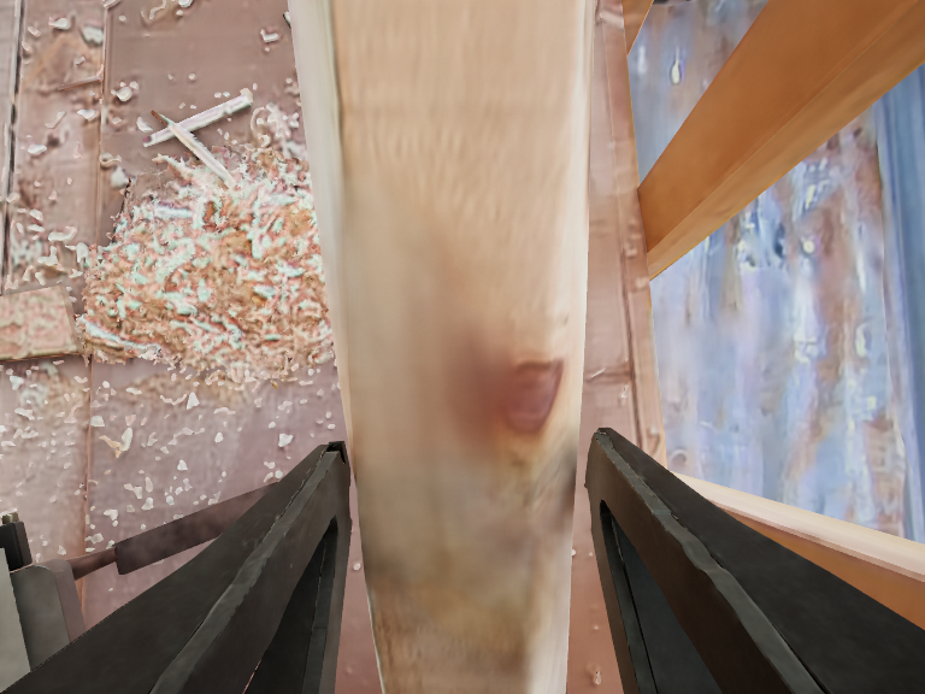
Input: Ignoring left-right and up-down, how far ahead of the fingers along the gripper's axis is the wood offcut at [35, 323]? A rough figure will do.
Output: 20 centimeters.
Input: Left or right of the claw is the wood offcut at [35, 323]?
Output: Left.
